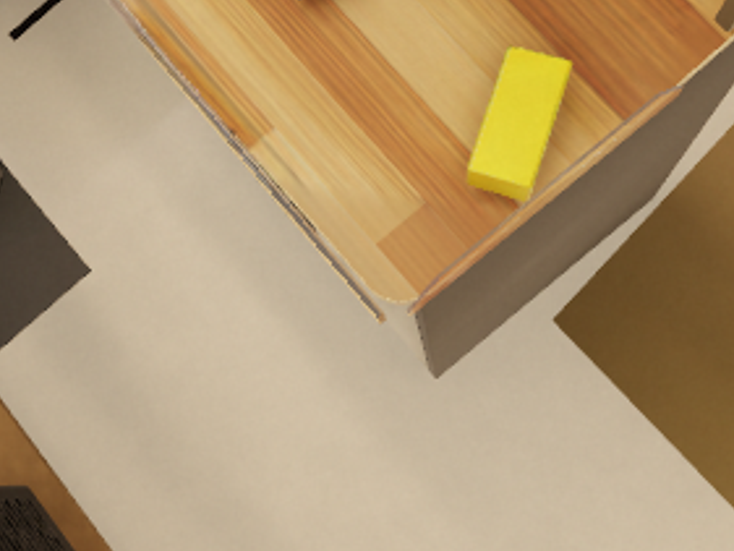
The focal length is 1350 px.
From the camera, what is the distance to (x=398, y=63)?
63.9 centimetres

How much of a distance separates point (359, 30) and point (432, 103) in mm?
50

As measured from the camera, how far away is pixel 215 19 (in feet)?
2.13

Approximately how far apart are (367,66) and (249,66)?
5.6 centimetres

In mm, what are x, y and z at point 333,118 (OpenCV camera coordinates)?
(-16, -74, 637)

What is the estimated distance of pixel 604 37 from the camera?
24.99 inches

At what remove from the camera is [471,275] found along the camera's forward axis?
696 millimetres

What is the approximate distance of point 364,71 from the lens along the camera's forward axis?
64.0cm

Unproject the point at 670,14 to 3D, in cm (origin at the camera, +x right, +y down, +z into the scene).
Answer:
(13.8, -12.0, 63.4)

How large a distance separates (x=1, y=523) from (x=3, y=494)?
0.05 meters

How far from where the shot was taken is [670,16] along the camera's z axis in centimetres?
63.4

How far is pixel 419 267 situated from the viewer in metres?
0.62

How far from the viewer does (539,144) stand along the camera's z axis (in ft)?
1.97
